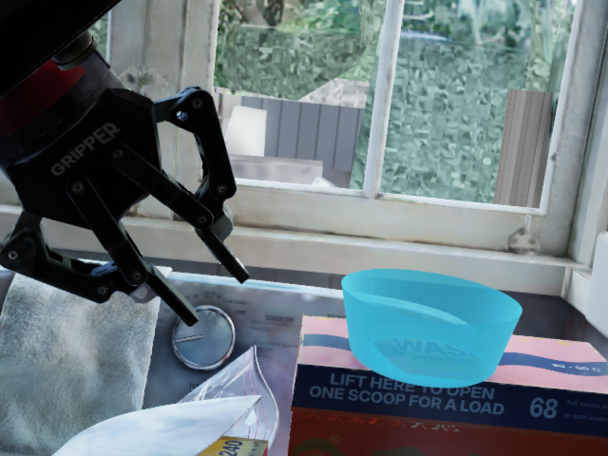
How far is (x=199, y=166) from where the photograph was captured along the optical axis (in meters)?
1.05

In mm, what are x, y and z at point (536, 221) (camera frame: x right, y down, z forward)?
(339, -9, 1078)

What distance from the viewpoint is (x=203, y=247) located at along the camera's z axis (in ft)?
3.38

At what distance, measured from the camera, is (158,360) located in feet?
2.56

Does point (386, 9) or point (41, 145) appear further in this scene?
point (386, 9)

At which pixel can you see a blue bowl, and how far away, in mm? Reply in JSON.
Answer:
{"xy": [444, 315], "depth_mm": 540}

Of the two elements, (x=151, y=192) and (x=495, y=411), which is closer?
(x=151, y=192)

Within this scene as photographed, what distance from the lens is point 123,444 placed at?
1.534 feet

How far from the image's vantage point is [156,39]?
1016 millimetres

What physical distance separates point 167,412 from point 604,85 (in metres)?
0.79

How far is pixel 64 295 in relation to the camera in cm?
76.7

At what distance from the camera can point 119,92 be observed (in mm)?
364

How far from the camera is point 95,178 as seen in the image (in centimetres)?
37.2

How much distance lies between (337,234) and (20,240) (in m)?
0.73

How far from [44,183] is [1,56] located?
0.361 feet

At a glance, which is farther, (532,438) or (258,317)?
(258,317)

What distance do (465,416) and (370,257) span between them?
0.56 meters

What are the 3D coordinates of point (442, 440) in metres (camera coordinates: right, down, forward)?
(0.090, 0.139, 0.482)
